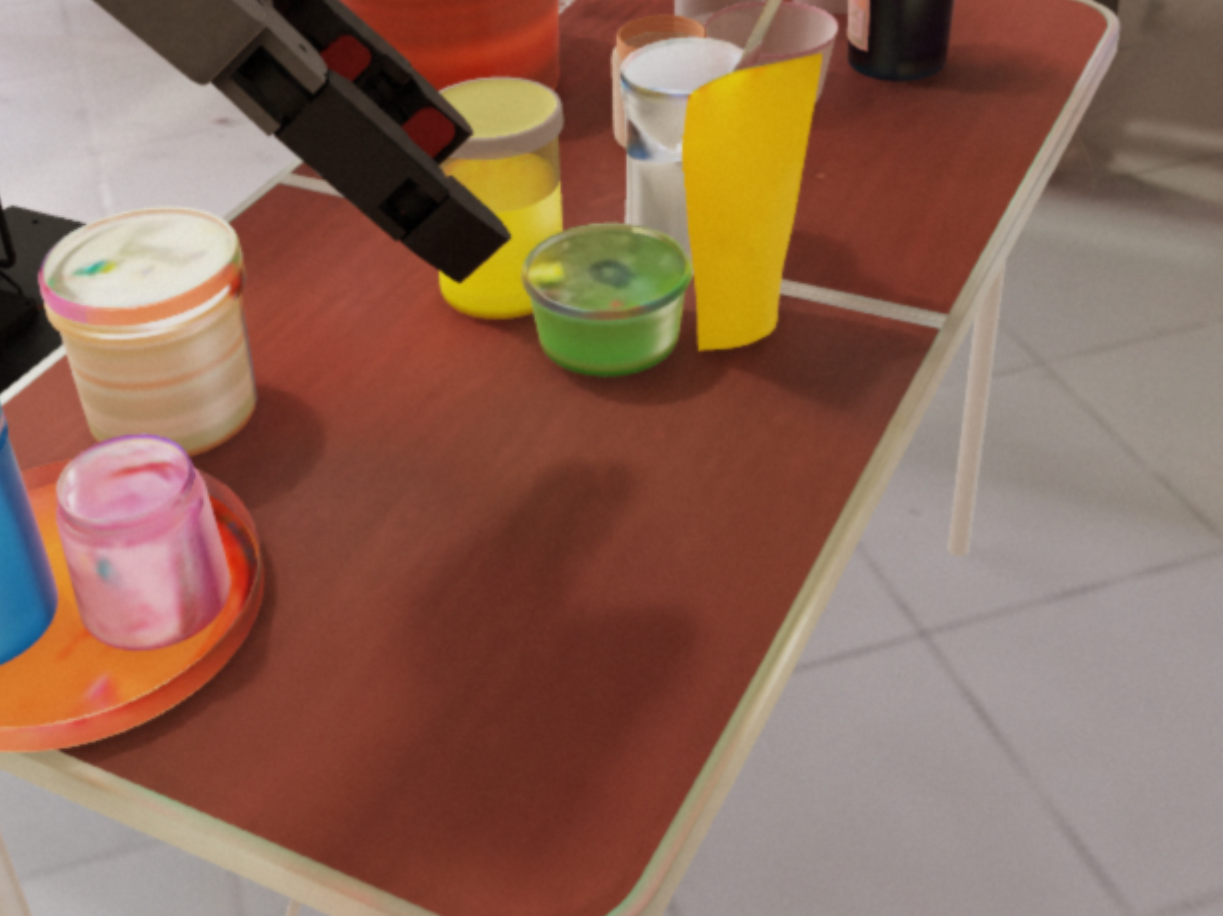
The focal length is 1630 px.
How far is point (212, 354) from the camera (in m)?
1.080
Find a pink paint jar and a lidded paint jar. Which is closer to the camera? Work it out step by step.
Pink paint jar: pixel (160, 565), depth ≈ 92.6 cm
Lidded paint jar: pixel (136, 378), depth ≈ 106.6 cm
Compare the depths: 92.6 < 106.6
Closer to the camera: pink paint jar
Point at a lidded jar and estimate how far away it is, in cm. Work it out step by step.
Pixel: (884, 6)
Endpoints: (848, 3), (953, 6)
Size in pixels = sqrt((953 - 848)^2 + (6 - 3)^2) = 105 px
Physical size ≈ 9.2 cm
Distance = focal length * physical size / size in pixels = 1630 * 9.2 / 105 = 142.8 cm
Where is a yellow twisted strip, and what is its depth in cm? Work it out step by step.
Pixel: (747, 220)
Endpoints: (709, 348), (757, 66)
Size in pixels = sqrt((757 - 709)^2 + (348 - 66)^2) = 286 px
Physical size ≈ 20.3 cm
Distance = focal length * physical size / size in pixels = 1630 * 20.3 / 286 = 115.7 cm
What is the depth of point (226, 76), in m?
0.816
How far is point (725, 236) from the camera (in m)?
1.117
